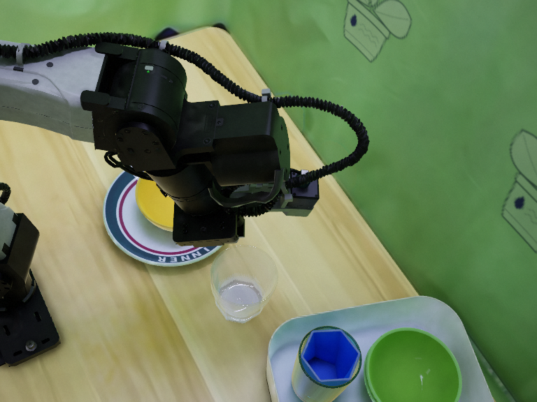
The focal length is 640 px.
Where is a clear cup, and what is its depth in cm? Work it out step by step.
Location: (256, 283)
Opposite edges: (223, 250), (262, 309)
Span in the image = sqrt((262 - 223)^2 + (309 - 250)^2) = 71 px
Physical span ≈ 8.9 cm
Distance = focal length * physical span / span in the image = 640 * 8.9 / 71 = 80.2 cm
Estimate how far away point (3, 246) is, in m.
0.70
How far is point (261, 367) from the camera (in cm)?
83.2
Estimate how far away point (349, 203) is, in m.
0.99
